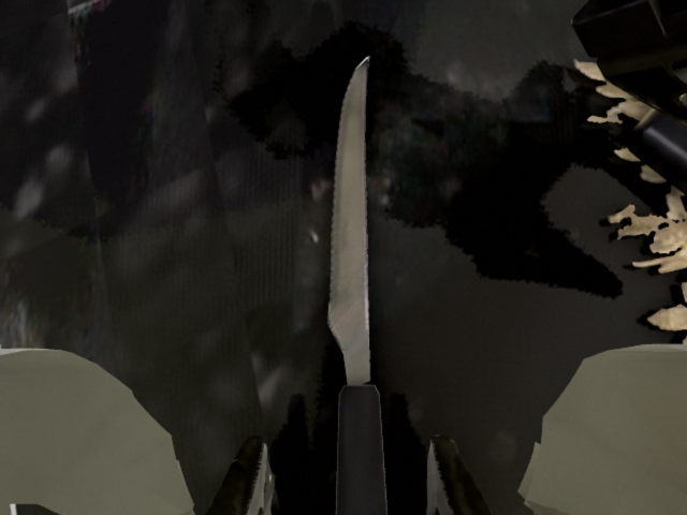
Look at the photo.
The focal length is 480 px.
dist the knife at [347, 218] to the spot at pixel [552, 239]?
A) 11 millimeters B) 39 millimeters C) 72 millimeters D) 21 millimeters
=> C
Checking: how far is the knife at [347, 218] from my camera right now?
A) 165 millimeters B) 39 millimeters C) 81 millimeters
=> A
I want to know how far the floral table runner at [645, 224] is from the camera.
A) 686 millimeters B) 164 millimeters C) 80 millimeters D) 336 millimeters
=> B
